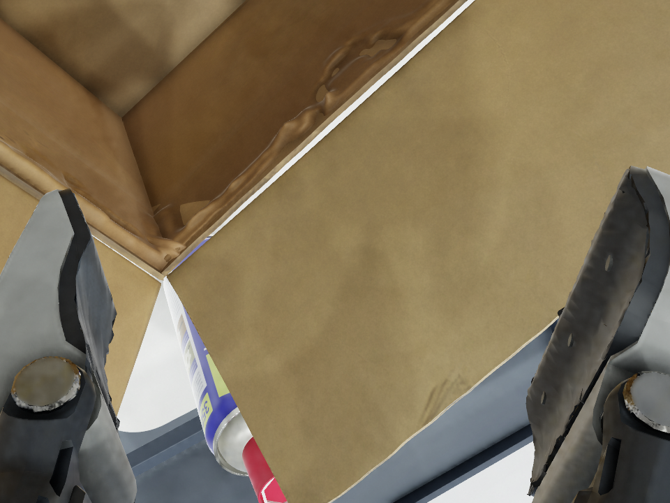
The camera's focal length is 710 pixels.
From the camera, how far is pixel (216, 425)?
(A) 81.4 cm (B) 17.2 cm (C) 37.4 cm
(C)
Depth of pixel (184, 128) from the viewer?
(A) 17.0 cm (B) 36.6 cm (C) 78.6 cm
(B)
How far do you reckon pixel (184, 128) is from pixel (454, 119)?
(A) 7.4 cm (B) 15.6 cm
(B)
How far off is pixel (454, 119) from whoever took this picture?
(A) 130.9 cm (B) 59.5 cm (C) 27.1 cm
(C)
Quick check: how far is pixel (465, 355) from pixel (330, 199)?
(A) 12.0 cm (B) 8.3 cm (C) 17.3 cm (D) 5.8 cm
(B)
